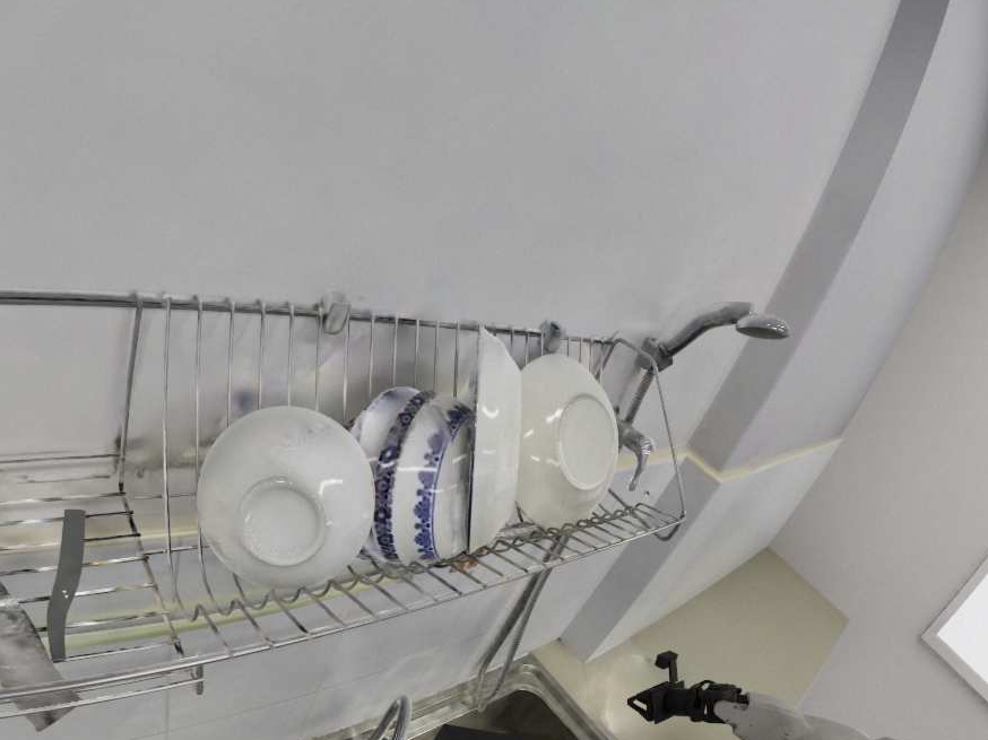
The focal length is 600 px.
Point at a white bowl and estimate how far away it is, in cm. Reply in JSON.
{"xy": [314, 503], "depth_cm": 36.9}
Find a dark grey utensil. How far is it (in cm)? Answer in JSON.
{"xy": [68, 551], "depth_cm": 35.7}
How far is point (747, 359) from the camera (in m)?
1.101
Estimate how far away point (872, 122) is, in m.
0.854
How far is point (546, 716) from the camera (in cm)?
124.7
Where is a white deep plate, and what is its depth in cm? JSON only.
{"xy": [499, 425], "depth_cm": 44.4}
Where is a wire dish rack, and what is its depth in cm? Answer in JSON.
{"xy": [325, 315], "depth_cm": 47.8}
